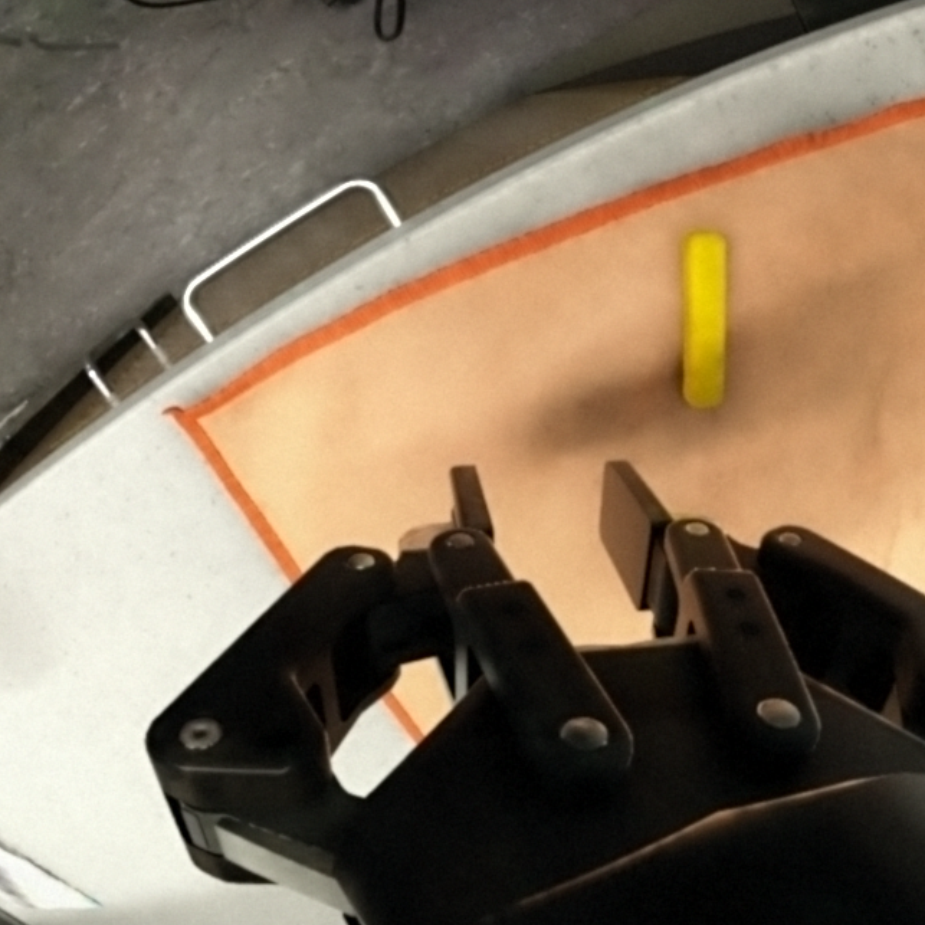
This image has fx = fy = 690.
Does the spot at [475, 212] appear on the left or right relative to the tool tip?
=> Left.
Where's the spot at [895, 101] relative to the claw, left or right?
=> Right.
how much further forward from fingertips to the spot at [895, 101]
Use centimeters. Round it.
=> ~3 cm.
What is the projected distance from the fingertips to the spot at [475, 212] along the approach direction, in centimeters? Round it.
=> ~4 cm.
